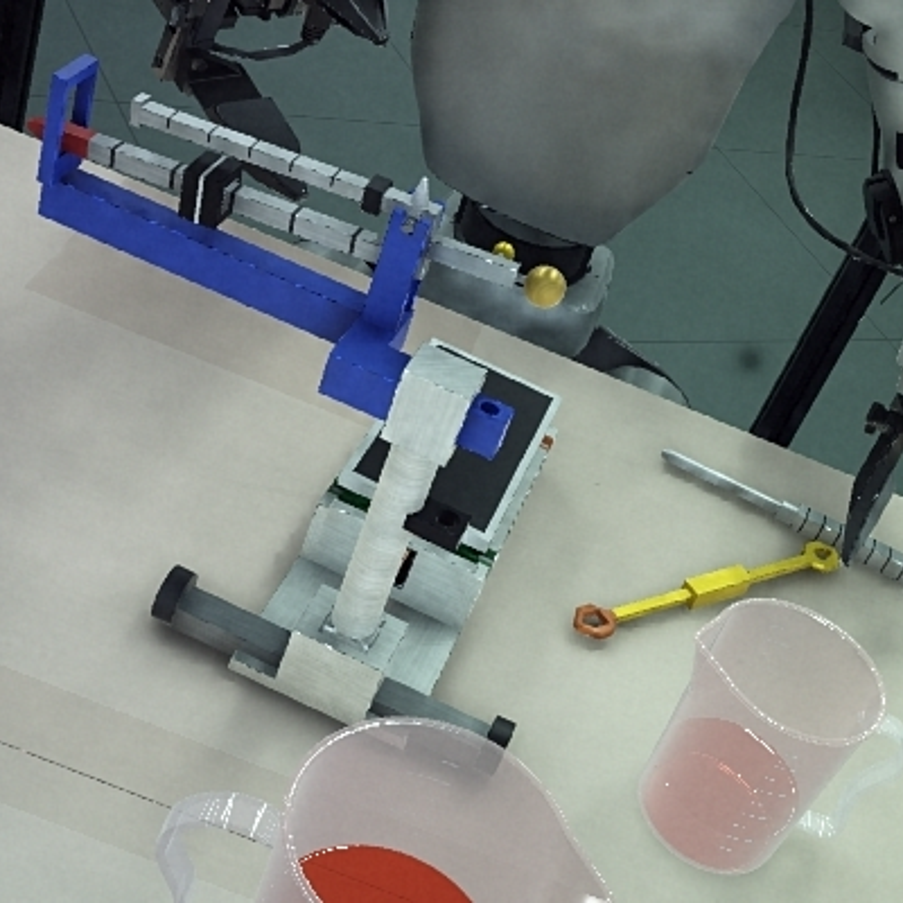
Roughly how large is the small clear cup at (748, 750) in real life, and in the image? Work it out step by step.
True size ~ 11.8 cm
Opposite edges: (655, 837), (862, 645)
Size in the image = sqrt((862 - 655)**2 + (837 - 645)**2) = 282 px
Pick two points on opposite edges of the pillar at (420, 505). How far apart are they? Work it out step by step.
True size ~ 3.8 cm
Opposite edges: (374, 491), (469, 520)
Size in the image = sqrt((469 - 374)**2 + (520 - 491)**2) = 99 px
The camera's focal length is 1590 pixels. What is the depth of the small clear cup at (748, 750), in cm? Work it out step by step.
Depth = focal length * true size / size in the image = 1590 * 11.8 / 282 = 66.5 cm
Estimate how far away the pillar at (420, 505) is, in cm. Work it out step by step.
Depth = focal length * true size / size in the image = 1590 * 3.8 / 99 = 61.0 cm
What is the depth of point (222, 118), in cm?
64.9
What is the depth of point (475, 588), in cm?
69.8
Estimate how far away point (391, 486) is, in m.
0.59
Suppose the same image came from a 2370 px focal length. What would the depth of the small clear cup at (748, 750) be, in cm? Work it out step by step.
Depth = focal length * true size / size in the image = 2370 * 11.8 / 282 = 99.2 cm
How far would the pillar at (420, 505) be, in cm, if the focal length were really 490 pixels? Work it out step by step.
Depth = focal length * true size / size in the image = 490 * 3.8 / 99 = 18.8 cm
